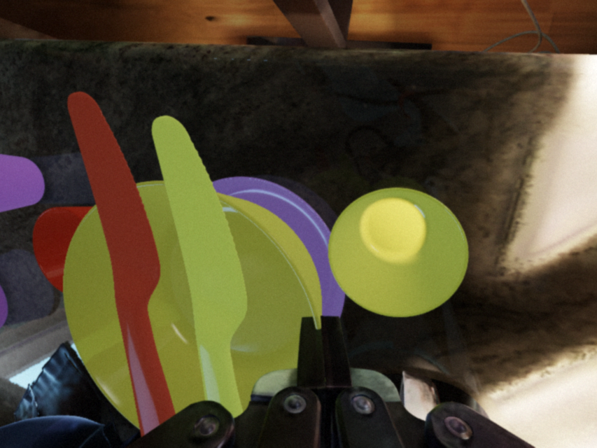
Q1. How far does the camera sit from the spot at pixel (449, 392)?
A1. The camera is separated from the spot at pixel (449, 392) by 24.8 cm.

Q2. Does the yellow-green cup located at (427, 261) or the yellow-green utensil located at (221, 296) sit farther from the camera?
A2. When the yellow-green cup located at (427, 261) and the yellow-green utensil located at (221, 296) are compared by camera distance, the farther is the yellow-green cup.

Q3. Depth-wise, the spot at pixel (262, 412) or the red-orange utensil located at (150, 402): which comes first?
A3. Comparing the spot at pixel (262, 412) and the red-orange utensil located at (150, 402), the smaller distance from the camera belongs to the spot at pixel (262, 412).

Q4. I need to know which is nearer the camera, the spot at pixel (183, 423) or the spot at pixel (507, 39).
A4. In this photo, of the spot at pixel (183, 423) and the spot at pixel (507, 39), the one closer to the camera is the spot at pixel (183, 423).

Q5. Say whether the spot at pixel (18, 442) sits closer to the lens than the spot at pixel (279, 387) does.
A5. nope

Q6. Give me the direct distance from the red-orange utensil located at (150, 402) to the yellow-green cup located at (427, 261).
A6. The red-orange utensil located at (150, 402) and the yellow-green cup located at (427, 261) sit about 18.5 cm from each other.

